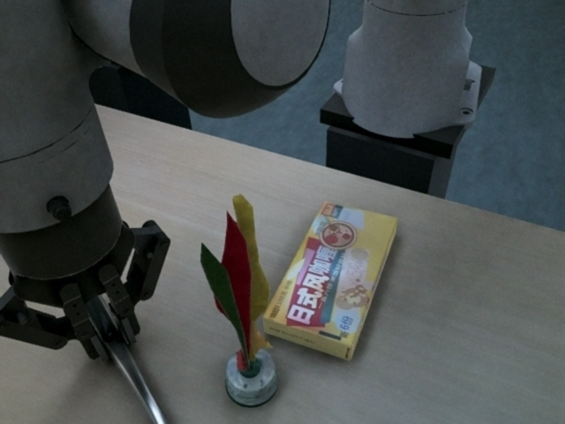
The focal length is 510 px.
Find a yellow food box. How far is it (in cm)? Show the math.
Position in the image: (342, 289)
Opposite edges: (292, 261), (375, 290)
Apparent size = sqrt((375 - 292)^2 + (290 - 261)^2) = 88 px
Real size: about 7.7 cm
Distance = focal length * real size / apparent size = 510 * 7.7 / 88 = 44.6 cm
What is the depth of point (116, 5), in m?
0.219
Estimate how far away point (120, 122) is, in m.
0.678
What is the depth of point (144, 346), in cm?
42.6
